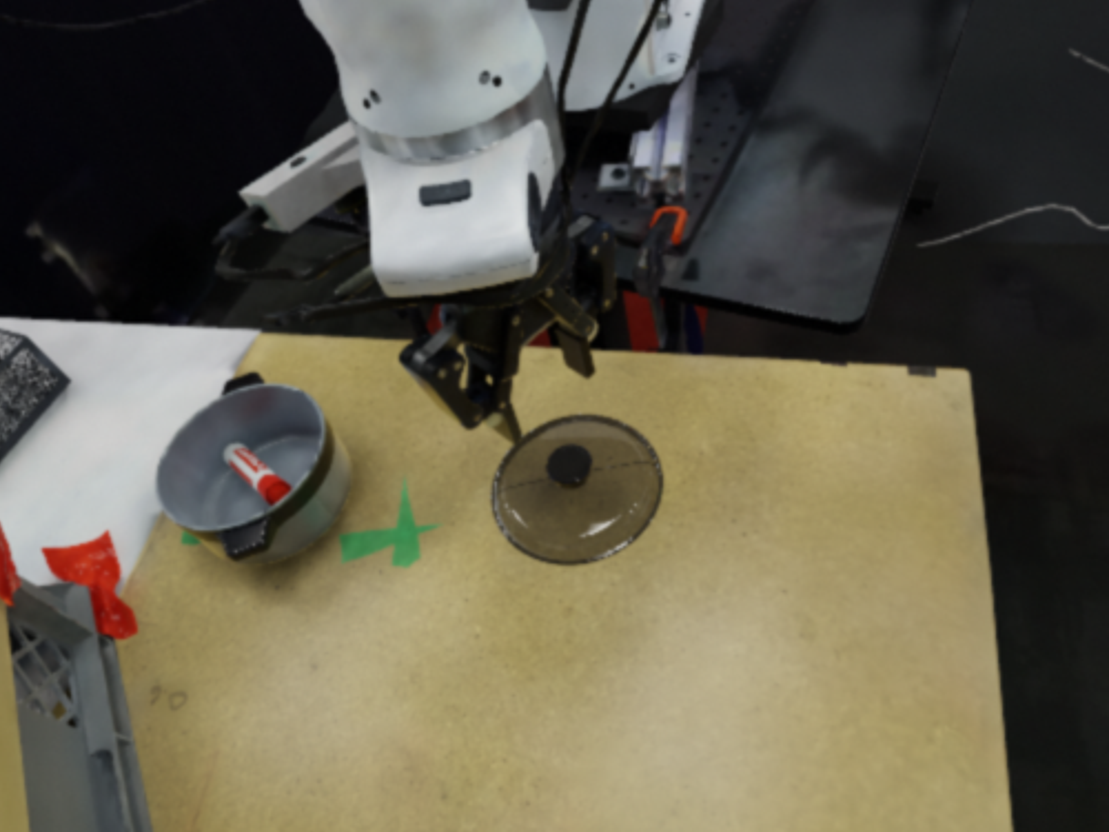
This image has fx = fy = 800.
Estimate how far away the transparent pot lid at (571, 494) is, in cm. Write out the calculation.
Physical size ≈ 11.9 cm
Opposite edges: (517, 549), (636, 430)
Apparent size = √((636 − 517)² + (549 − 430)²) = 168 px
Distance from the camera = focal length × physical size ÷ apparent size = 800 × 11.9 ÷ 168 = 56.7 cm
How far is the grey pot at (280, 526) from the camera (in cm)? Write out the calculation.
Physical size ≈ 12.1 cm
Opposite edges: (195, 536), (321, 410)
Apparent size = √((321 − 195)² + (536 − 410)²) = 178 px
Distance from the camera = focal length × physical size ÷ apparent size = 800 × 12.1 ÷ 178 = 54.4 cm
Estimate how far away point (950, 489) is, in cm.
52.3
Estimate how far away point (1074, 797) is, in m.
1.024
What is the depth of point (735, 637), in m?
0.488
